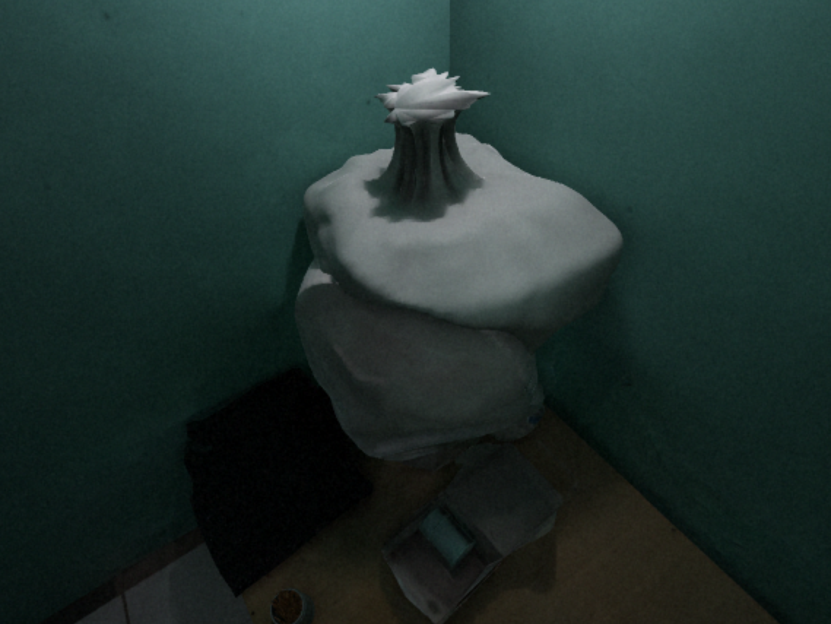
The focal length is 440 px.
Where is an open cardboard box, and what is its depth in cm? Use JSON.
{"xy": [510, 504], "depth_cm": 61.9}
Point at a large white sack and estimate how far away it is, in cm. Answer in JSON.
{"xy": [416, 218], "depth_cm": 44.8}
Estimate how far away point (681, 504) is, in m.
0.622
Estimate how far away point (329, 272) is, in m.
0.484
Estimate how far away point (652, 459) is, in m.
0.628
